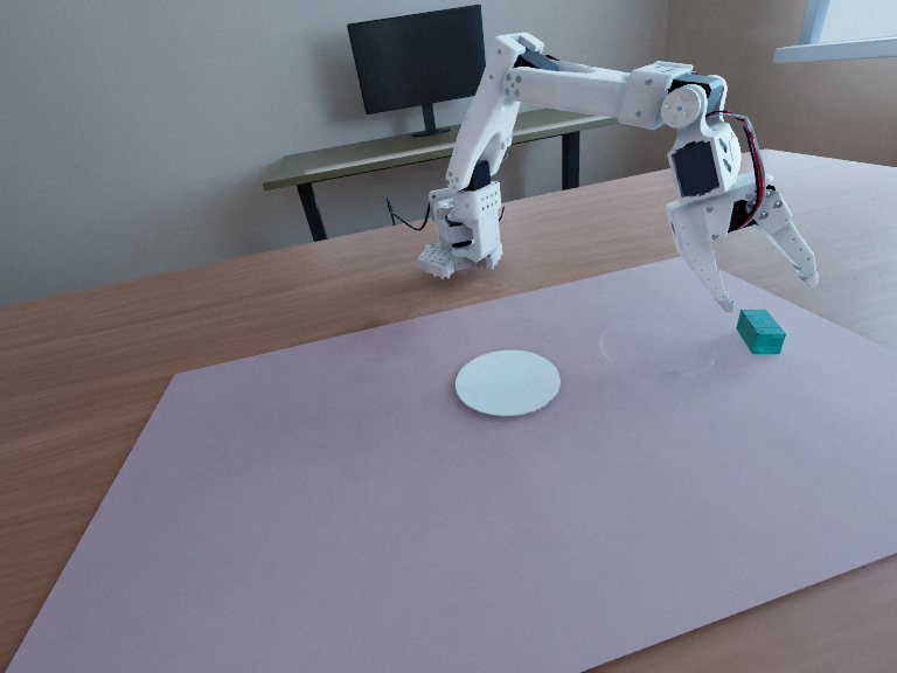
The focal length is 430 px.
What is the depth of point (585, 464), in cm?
28.7
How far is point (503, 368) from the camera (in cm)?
38.3
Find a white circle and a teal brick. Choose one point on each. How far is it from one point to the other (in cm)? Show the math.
White circle: pixel (529, 373), depth: about 37.3 cm
Teal brick: pixel (756, 326), depth: about 35.3 cm
Offset across the image: about 18.7 cm
Depth offset = 37.3 - 35.3 = 2.0 cm
Distance = sqrt(offset across the image^2 + depth offset^2) = sqrt(18.7^2 + 2.0^2) = 18.8 cm
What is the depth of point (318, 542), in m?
0.265
